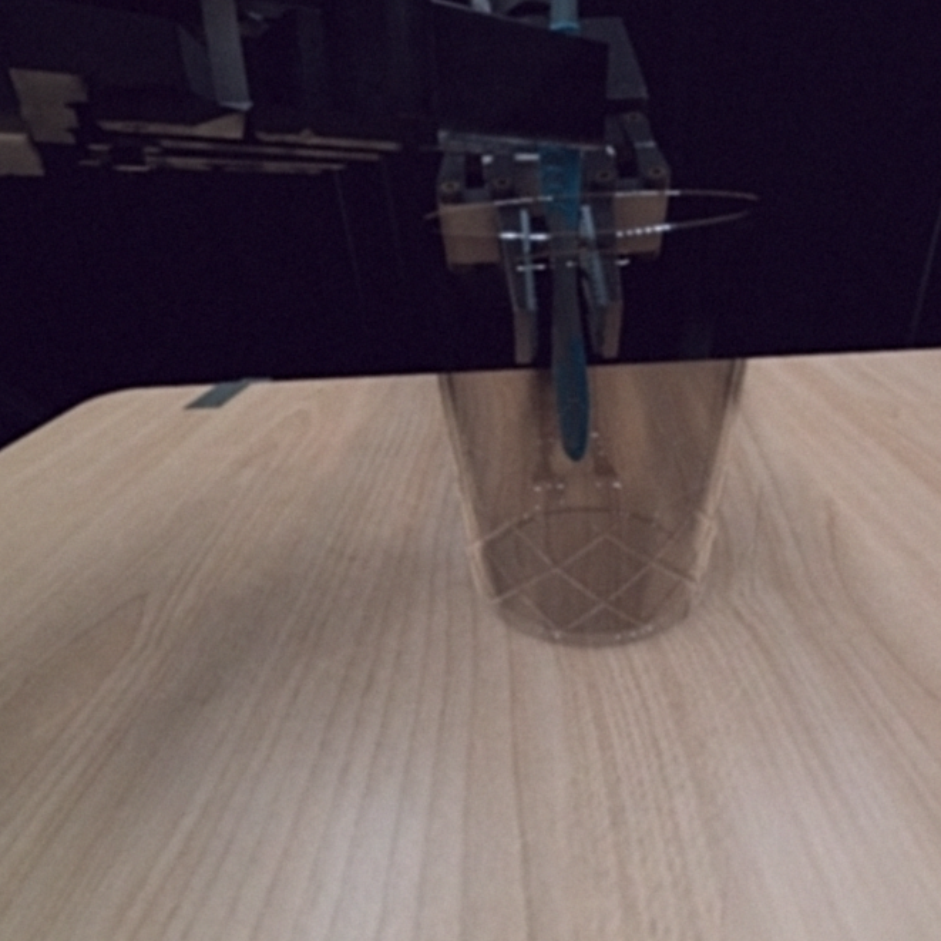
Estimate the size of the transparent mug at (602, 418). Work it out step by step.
Actual size ≈ 12.3 cm
Edges: (590, 193), (616, 646)
Size in the image = √((616 - 590)² + (646 - 193)²) = 454 px
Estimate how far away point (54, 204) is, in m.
1.38
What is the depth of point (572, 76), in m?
0.15
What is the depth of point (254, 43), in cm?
115.8
